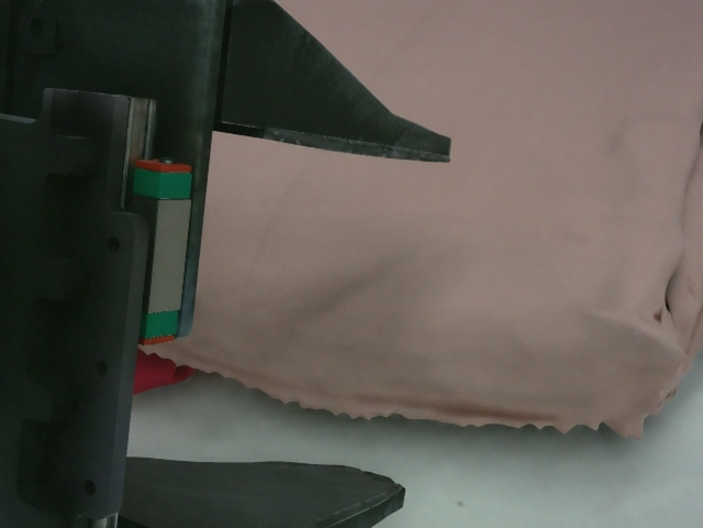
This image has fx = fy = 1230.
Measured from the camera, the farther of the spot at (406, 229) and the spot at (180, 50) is the spot at (406, 229).
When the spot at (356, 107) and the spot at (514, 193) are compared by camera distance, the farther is the spot at (514, 193).
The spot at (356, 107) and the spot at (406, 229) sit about 7.5 cm from each other.
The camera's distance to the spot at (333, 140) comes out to 22.8 cm.
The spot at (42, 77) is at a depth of 21.9 cm.
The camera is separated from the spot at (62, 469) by 20.2 cm.
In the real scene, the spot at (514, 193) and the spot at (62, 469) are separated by 14.1 cm, point to point.
